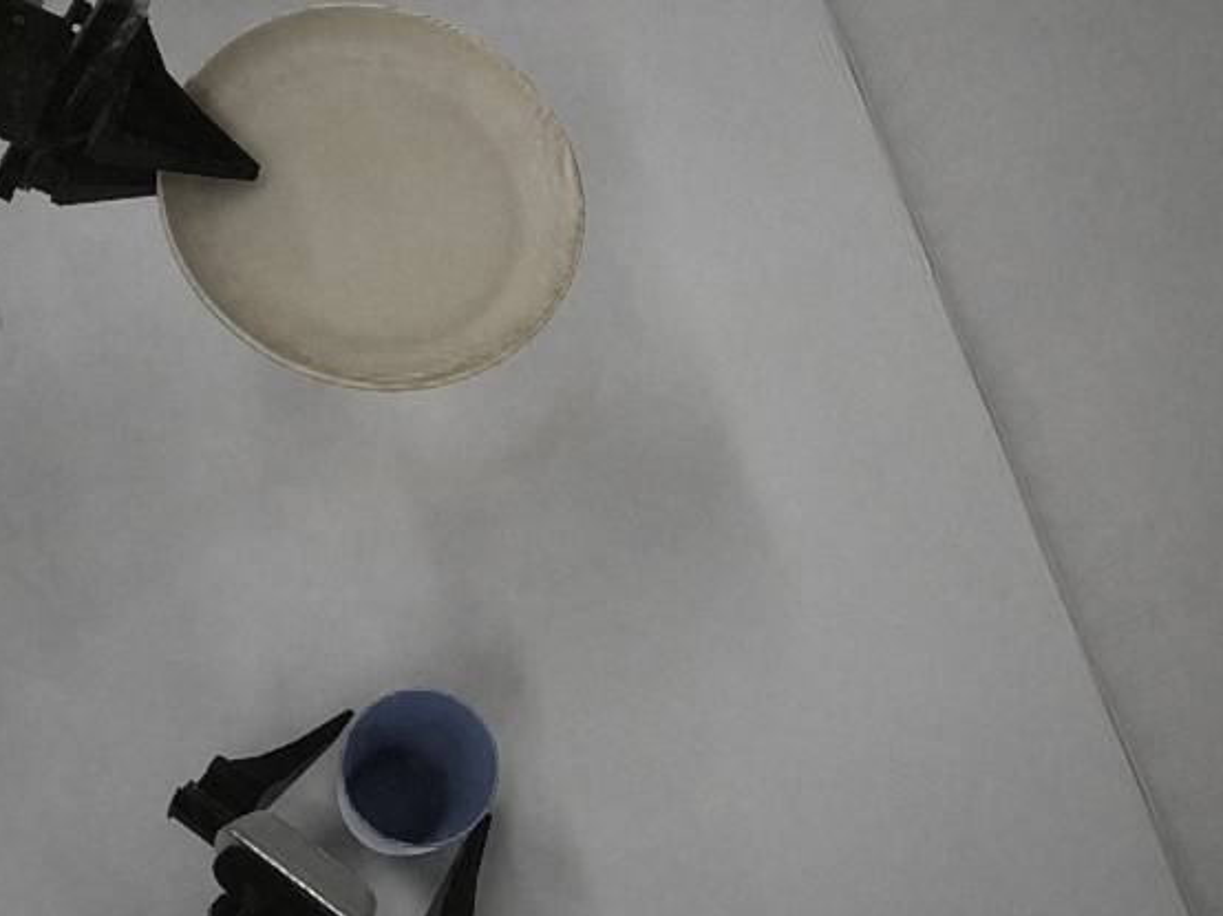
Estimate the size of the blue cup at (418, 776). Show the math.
Actual size ~ 8.0 cm
Edge pixels: (418, 687), (418, 854)
Size in pixels = 854 - 687 = 167 px
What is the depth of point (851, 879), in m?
0.90
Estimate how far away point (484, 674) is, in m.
0.90
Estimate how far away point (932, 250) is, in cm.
106.3
